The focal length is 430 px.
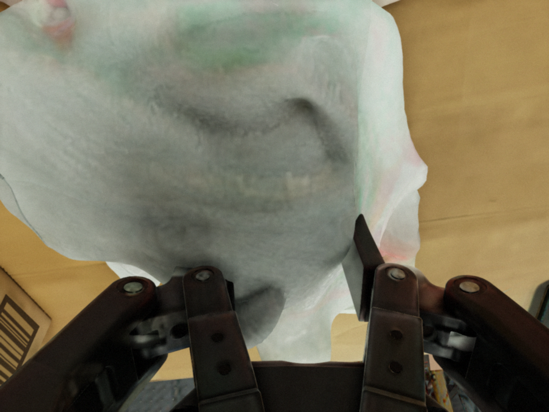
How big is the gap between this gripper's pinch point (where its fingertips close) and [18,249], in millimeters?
196

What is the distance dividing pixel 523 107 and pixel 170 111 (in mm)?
173

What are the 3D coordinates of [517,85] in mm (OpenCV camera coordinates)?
(114, -57, 201)

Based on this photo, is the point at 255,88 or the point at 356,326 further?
the point at 356,326

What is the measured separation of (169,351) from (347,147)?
8.1cm

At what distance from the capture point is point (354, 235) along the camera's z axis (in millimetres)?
146

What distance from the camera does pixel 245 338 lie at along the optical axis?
0.134m

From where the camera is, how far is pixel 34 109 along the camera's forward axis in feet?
0.398

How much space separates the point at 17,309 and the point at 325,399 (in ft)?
0.876

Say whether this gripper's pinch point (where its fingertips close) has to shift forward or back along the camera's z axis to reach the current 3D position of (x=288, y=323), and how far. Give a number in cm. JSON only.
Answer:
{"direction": "forward", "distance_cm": 2.2}

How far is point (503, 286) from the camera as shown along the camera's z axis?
29.5 cm

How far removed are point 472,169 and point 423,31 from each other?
84 millimetres

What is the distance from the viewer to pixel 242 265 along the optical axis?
132 mm

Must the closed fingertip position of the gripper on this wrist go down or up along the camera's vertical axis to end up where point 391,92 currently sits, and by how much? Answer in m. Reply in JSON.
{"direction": "up", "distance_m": 0.051}

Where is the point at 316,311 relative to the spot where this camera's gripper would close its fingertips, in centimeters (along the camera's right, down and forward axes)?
(1.3, 3.8, 2.7)

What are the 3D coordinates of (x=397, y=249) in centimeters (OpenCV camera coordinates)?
(6.3, 2.2, 22.0)

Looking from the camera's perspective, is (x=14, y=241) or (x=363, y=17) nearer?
(x=363, y=17)

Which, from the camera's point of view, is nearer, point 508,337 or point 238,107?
point 508,337

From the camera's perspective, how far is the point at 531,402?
0.315 ft

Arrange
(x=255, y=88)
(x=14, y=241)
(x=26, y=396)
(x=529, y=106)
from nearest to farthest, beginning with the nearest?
(x=26, y=396) → (x=255, y=88) → (x=529, y=106) → (x=14, y=241)

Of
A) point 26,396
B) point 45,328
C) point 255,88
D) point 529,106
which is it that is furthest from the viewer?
point 45,328

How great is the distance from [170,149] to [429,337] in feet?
0.306

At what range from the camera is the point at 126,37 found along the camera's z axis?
0.127m

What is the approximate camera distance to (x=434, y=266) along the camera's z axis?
11.07 inches

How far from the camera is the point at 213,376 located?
8.6 cm

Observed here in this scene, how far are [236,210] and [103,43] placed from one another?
6.4cm

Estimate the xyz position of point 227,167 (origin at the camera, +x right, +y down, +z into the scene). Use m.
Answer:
(-0.014, -0.012, 0.131)
